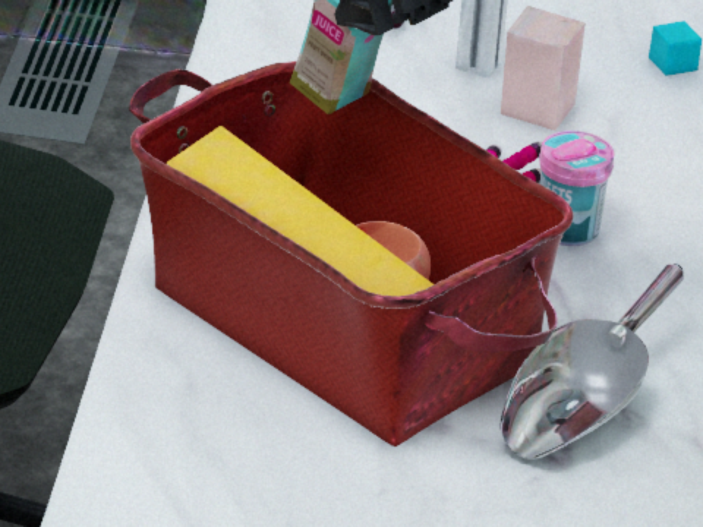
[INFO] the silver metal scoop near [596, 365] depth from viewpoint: 3.2 m
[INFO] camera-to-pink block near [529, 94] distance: 3.6 m
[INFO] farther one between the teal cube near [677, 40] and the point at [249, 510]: the teal cube near [677, 40]
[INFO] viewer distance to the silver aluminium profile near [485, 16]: 3.6 m
